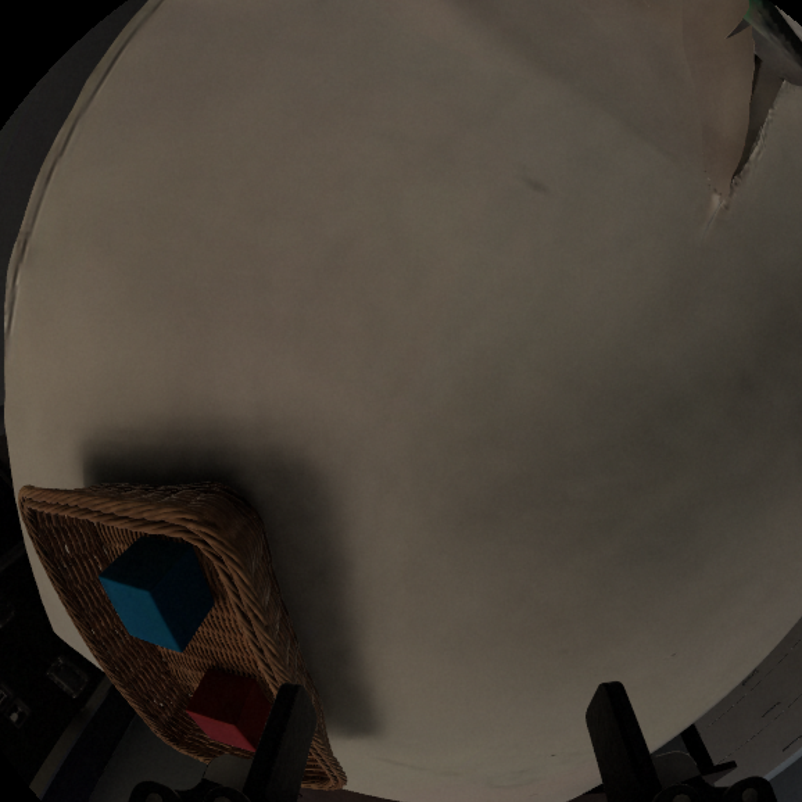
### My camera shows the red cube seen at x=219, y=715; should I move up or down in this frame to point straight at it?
Down

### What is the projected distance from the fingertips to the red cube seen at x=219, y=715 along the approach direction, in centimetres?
4.2 centimetres

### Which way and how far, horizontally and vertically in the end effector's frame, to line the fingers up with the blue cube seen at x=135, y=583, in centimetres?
Left 17.2 centimetres and down 1.9 centimetres

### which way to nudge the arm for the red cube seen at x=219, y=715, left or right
Left

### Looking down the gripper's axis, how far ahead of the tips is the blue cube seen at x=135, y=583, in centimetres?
4.0 centimetres

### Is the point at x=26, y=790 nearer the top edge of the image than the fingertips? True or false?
False

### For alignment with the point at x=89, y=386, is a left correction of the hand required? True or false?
True

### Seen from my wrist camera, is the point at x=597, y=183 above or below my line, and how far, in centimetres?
Up 17.0 centimetres

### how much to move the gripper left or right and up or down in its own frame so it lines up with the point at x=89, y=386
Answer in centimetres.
Left 23.5 centimetres and up 8.2 centimetres

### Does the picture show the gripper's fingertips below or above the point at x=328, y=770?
Above

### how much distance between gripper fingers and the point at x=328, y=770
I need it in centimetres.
22.5 centimetres

